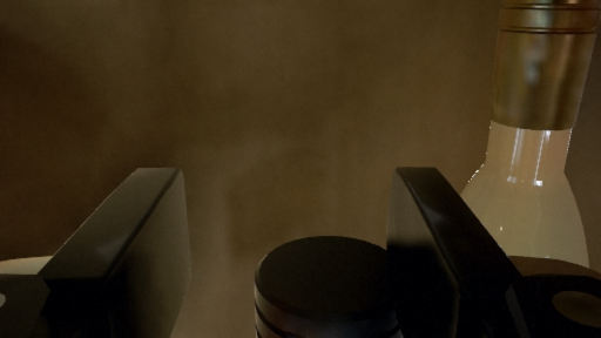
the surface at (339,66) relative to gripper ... Right: 1 cm, up: 2 cm, forward: 6 cm.
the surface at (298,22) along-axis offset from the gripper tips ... 5 cm.
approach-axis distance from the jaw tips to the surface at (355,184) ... 7 cm.
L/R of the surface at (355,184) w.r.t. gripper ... Right.
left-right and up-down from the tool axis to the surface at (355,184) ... Right: 2 cm, down: 2 cm.
